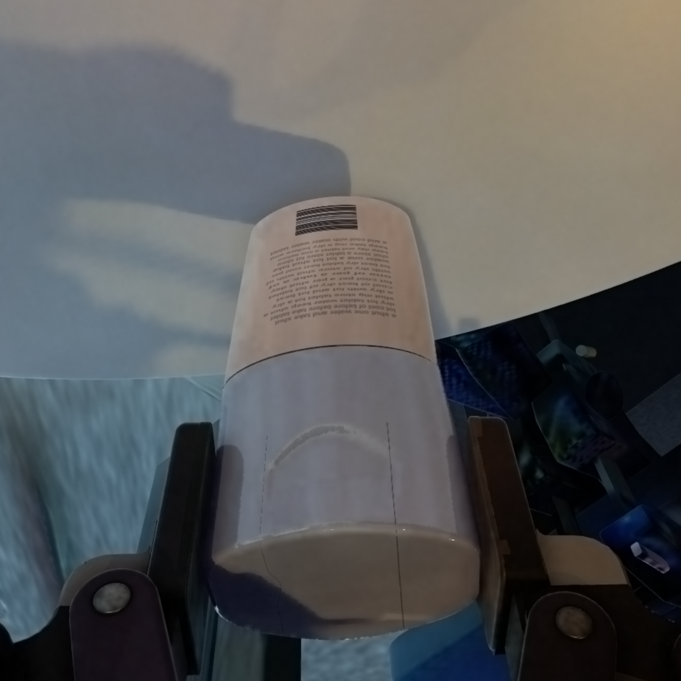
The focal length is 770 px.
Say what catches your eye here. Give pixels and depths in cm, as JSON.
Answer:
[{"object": "deodorant bottle", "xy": [343, 288], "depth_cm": 17.3}]

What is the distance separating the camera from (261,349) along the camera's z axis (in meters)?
0.161

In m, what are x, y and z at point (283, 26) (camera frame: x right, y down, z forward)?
(-0.016, -0.090, 0.222)

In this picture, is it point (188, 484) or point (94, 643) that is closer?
point (94, 643)

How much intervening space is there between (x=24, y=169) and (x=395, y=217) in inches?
4.83

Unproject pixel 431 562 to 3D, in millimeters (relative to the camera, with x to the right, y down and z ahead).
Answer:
(15, 36, 125)

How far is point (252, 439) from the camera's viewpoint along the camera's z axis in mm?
140

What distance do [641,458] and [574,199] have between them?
19.3cm

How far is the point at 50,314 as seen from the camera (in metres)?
0.277

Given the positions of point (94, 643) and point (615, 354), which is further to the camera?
point (615, 354)

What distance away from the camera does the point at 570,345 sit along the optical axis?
4.371 ft

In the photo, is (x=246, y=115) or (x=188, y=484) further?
(x=246, y=115)

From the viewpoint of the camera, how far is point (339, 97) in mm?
233

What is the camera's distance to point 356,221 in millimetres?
202

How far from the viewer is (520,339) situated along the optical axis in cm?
38.8

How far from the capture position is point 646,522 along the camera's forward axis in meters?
0.336

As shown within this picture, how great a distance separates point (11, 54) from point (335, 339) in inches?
5.62

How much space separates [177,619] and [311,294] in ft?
0.265
